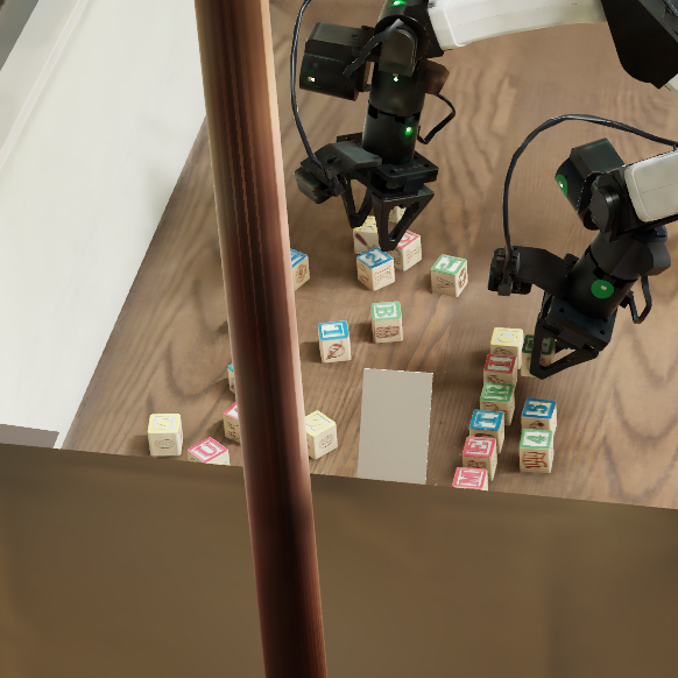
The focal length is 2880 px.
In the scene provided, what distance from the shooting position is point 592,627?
1.898 metres

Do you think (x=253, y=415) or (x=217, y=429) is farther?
(x=217, y=429)

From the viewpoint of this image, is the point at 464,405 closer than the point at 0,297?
No

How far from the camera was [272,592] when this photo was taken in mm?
1876

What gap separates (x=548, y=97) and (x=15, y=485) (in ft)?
5.013

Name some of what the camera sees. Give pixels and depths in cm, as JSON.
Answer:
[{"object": "green topped block", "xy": [535, 443], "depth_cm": 279.1}, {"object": "yellow topped block", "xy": [161, 433], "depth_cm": 284.0}]

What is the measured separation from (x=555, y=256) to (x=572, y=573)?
0.953 m

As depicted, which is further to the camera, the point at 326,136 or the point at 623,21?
the point at 326,136

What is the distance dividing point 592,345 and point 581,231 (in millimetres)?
389

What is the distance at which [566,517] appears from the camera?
1847 mm

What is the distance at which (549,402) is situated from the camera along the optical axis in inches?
111.80

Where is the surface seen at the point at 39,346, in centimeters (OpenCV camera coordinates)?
(-29.0, 0.7, 278.2)

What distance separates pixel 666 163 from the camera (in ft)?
8.415

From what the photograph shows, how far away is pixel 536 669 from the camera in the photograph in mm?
1932

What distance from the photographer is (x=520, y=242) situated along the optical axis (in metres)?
3.114

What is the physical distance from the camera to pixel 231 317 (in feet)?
5.749

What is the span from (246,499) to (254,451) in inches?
3.88

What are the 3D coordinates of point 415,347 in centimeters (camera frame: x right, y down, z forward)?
(7.9, 0.9, 297.5)
